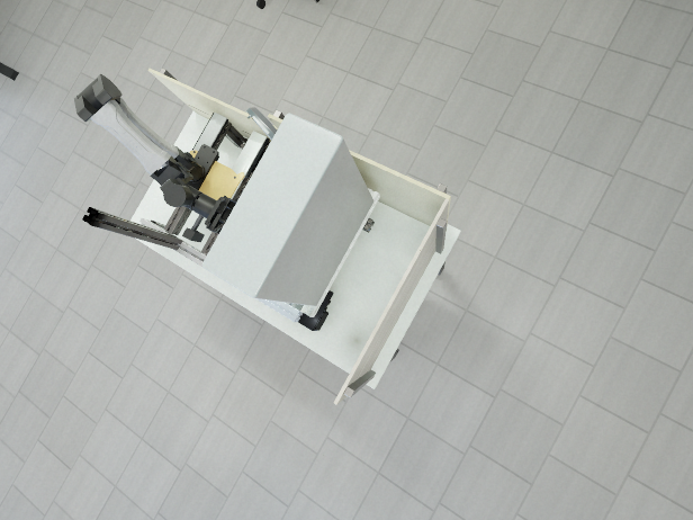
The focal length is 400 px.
the washing machine door seen at x=268, y=126 camera distance = 1.01 metres
how much farther the spot at x=210, y=326 is than the spot at x=515, y=433 = 0.42 metres
point-to-point distance the spot at x=257, y=442–the washing machine door seen at x=268, y=126 = 1.74 metres
